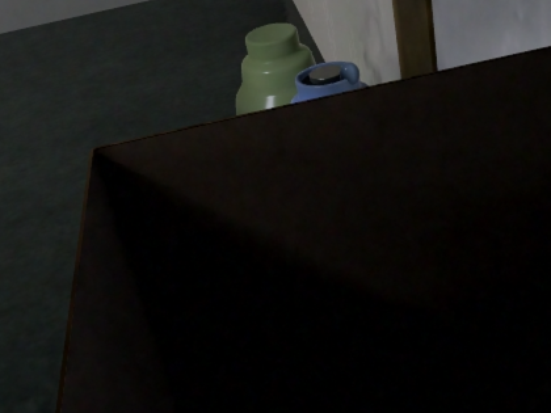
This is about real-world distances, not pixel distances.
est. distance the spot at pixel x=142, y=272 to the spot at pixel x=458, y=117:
0.138 meters
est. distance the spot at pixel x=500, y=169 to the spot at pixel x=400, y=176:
0.041 meters
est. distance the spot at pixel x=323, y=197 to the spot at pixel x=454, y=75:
0.069 meters
